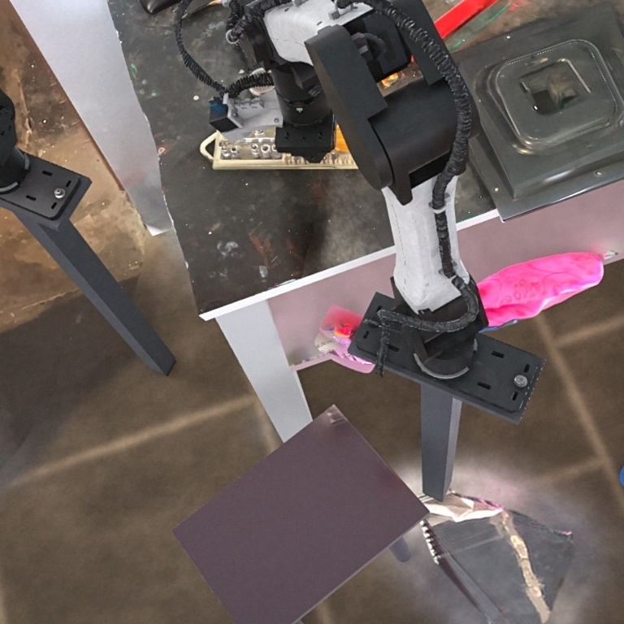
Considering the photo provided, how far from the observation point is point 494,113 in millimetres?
1125

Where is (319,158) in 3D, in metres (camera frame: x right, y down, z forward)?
(0.009, -0.188, 1.097)

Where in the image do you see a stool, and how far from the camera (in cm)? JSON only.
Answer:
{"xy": [276, 577], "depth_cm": 123.5}

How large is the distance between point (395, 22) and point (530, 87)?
544 mm

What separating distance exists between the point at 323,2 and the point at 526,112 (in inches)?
16.85

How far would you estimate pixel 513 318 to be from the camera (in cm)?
119.8

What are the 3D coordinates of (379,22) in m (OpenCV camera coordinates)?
(0.052, -0.223, 0.689)

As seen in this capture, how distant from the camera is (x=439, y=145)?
27.03 inches

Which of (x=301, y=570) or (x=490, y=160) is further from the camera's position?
(x=301, y=570)

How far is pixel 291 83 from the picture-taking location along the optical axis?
935mm

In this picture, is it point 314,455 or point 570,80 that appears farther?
point 314,455

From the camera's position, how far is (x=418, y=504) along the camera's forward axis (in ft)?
4.102

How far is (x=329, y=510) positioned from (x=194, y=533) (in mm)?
195

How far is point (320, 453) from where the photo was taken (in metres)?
1.298

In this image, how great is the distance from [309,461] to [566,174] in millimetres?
537

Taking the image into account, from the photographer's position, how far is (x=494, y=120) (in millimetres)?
1121

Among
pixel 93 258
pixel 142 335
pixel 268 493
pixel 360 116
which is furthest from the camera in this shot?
pixel 142 335

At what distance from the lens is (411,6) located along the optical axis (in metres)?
0.669
